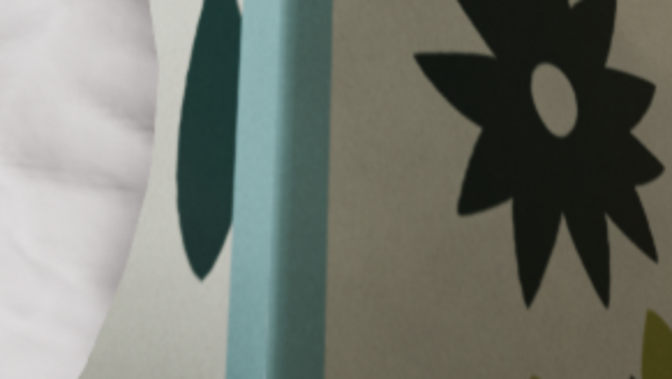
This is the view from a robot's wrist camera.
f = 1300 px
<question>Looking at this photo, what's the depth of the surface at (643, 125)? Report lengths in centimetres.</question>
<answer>12.1 cm.</answer>
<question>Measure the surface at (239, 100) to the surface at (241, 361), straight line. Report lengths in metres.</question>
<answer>0.018 m.</answer>
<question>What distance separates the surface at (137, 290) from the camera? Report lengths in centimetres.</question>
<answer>9.5 cm.</answer>
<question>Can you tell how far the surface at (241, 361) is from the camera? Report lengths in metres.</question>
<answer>0.084 m.</answer>
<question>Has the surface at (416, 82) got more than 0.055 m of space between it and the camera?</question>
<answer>Yes.</answer>
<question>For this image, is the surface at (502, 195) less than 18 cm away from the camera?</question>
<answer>Yes.</answer>
